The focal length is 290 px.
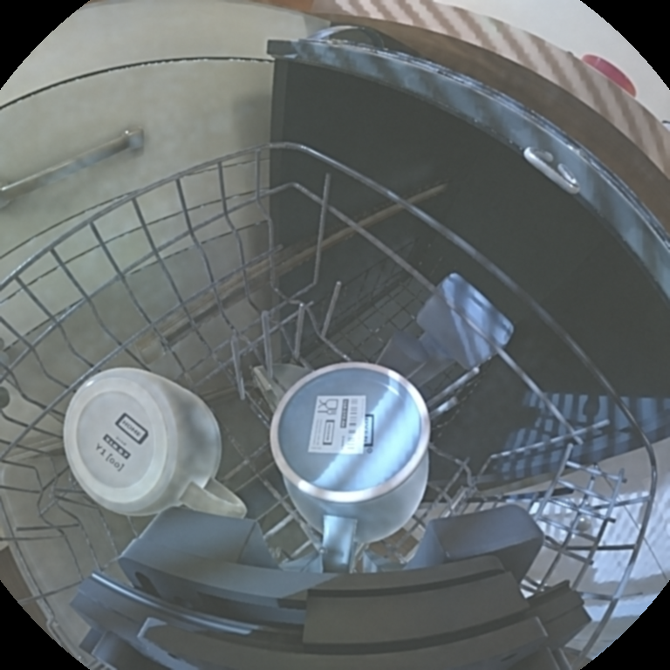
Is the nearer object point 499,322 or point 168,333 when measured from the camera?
point 499,322

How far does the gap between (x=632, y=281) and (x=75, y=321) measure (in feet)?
2.14

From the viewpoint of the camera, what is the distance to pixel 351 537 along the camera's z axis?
105 mm

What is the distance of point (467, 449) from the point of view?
1.151ft

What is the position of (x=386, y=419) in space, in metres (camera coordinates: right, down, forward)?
(0.024, 0.040, 0.130)

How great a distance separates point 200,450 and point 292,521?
1.191 feet

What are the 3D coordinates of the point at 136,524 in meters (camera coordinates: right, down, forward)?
(-0.266, 0.254, 0.257)

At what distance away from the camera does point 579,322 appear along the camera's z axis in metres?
0.30

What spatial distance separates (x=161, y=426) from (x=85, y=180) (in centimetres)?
22.0

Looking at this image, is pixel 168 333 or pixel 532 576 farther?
pixel 532 576

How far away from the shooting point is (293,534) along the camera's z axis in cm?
39.2

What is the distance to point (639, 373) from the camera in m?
0.13

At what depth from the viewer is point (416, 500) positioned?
13.2 cm

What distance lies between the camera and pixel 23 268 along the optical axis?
9.7cm

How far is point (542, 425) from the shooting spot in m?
0.22

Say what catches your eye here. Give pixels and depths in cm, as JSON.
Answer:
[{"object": "dishwasher rack", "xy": [447, 338], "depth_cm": 20.8}, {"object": "light blue mug", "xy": [336, 444], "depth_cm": 12.4}, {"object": "white mug", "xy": [125, 448], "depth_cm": 11.5}]

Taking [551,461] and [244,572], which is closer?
[244,572]

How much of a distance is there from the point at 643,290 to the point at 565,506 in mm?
239
